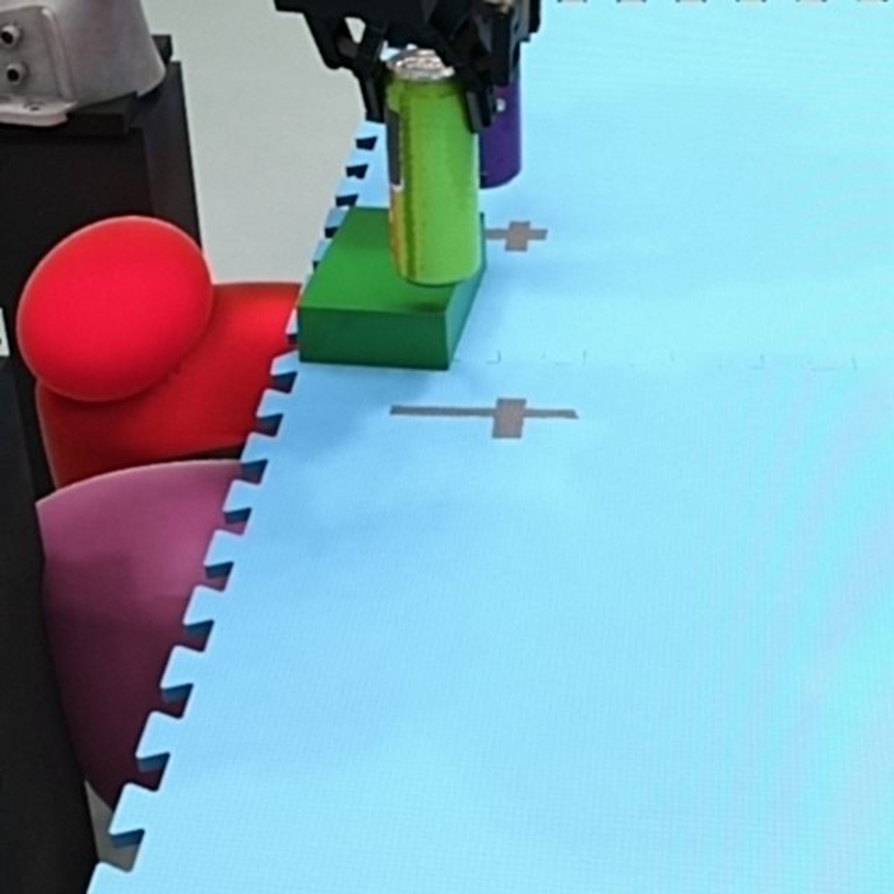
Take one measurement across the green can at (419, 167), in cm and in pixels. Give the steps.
True size ≈ 5.7 cm
Opposite edges: (387, 169), (477, 164)
Apparent size = √((477 − 387)² + (169 − 164)²) = 90 px
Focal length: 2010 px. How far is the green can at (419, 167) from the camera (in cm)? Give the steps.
Depth = focal length × true size ÷ apparent size = 2010 × 5.7 ÷ 90 = 127.3 cm
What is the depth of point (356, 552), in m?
1.19
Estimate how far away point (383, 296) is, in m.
1.37
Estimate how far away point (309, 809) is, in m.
1.01
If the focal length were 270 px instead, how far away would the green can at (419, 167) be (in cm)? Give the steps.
Depth = focal length × true size ÷ apparent size = 270 × 5.7 ÷ 90 = 17.1 cm
